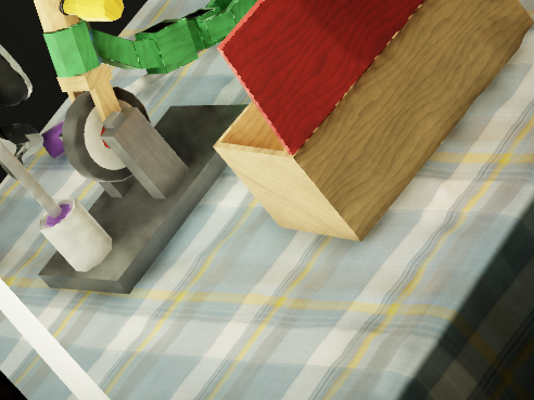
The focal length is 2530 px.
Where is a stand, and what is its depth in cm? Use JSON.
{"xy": [83, 255], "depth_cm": 147.3}
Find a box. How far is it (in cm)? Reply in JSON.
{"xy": [327, 38], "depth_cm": 131.0}
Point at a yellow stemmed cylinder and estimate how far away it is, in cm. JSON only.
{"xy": [113, 11], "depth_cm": 143.4}
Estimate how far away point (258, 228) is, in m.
1.419
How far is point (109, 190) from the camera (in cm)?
152.5
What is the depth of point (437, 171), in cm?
135.1
